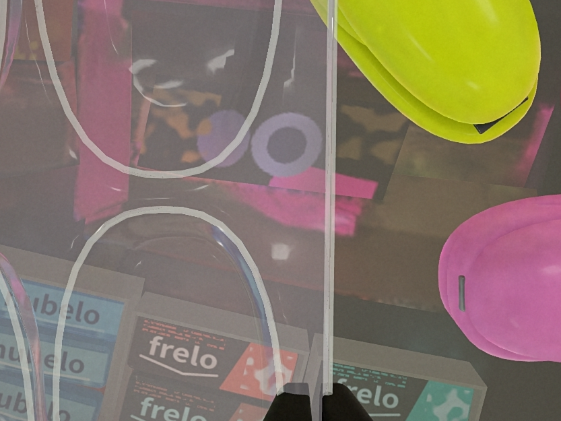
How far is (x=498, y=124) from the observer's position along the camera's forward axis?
0.404ft

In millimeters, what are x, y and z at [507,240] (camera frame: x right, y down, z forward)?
(41, 5, 119)

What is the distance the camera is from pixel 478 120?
0.374 feet

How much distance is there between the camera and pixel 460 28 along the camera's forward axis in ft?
0.340

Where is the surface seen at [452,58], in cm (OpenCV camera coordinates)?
(2.8, -2.4, 10.5)

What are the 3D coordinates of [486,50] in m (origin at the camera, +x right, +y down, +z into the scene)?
(0.033, -0.025, 0.105)

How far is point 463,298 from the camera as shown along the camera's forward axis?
0.123m

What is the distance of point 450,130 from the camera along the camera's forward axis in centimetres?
12.3

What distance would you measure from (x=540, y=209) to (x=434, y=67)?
3.6cm

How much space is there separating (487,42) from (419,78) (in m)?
0.012

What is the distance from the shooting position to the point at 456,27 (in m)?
0.104

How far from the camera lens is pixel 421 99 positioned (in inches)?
4.56

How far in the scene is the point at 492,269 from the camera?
117mm

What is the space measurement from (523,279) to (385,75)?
44mm

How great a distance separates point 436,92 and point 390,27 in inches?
0.53

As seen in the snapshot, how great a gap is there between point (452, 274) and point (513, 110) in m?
0.033

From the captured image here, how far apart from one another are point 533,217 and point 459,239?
0.014 m

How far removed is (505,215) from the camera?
0.401ft
